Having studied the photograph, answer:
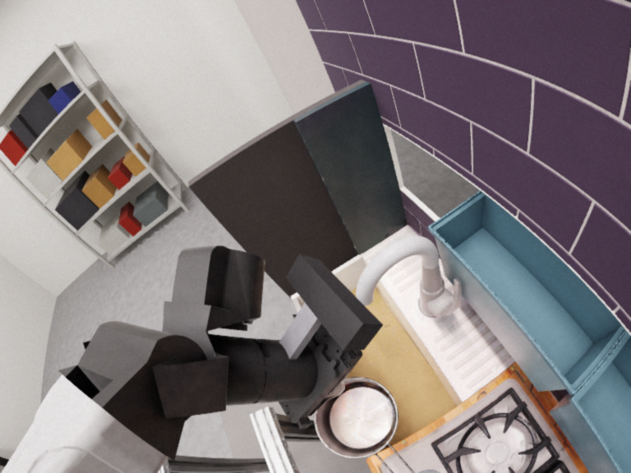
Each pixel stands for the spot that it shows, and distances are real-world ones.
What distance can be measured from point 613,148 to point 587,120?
0.023 m

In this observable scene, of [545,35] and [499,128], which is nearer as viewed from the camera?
[545,35]

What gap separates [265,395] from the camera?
206 mm

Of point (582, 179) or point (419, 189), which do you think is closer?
point (582, 179)

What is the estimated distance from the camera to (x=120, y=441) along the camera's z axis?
9.2 centimetres

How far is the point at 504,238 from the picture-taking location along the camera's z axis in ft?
1.134

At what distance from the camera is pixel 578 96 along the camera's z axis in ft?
0.360

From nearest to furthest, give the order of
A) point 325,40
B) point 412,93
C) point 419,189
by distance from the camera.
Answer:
point 412,93
point 325,40
point 419,189

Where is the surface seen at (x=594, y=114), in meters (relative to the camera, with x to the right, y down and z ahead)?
(0.159, -0.070, 0.105)

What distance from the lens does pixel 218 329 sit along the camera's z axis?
60.13 inches

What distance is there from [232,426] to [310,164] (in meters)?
1.031

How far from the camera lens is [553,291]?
11.10 inches

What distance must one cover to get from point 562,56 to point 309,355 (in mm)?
289

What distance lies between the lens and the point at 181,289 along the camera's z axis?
193 mm

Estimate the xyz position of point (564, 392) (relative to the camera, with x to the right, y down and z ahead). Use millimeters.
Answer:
(327, 205, 254)

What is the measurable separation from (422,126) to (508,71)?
158mm

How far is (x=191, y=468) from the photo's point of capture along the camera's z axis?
1.545 ft
